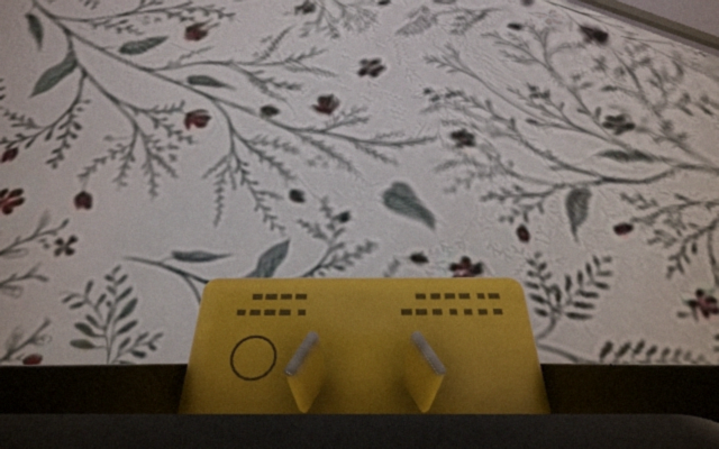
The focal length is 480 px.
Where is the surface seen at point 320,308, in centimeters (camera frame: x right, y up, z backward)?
(-0.7, -1.5, -8.4)

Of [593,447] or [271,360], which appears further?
[271,360]

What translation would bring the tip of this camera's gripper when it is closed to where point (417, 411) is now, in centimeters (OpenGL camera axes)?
(0.8, 0.6, 2.4)

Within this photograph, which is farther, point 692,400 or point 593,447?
point 692,400

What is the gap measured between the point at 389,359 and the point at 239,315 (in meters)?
0.027

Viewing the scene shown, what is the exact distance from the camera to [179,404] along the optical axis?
0.251 feet

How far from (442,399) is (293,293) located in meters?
0.031

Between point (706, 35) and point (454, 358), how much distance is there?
339mm

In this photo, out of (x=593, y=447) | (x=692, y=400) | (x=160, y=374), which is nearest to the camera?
(x=593, y=447)

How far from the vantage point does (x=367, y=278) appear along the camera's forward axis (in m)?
0.088

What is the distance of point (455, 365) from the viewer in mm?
78

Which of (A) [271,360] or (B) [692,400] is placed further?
(A) [271,360]

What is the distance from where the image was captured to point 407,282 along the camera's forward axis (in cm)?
8.7

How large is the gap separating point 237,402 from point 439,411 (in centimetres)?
3.1

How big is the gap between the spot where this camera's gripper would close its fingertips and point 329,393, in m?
0.025

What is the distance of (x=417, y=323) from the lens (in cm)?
8.2

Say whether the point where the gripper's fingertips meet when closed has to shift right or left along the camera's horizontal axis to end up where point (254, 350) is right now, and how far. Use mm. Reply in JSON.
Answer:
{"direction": "left", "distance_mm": 18}

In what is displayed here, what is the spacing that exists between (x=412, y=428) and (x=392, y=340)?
0.062m

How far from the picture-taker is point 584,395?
0.066 m

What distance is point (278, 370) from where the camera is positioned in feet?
0.254

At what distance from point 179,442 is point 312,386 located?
5.4 cm

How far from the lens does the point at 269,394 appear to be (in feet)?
0.247

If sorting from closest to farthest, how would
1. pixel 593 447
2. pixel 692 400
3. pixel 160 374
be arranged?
pixel 593 447 < pixel 692 400 < pixel 160 374

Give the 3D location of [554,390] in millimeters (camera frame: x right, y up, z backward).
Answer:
(30, -26, -75)

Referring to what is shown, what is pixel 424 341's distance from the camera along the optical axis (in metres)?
0.061

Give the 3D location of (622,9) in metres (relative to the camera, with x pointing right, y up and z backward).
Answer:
(0.175, 0.143, -0.319)
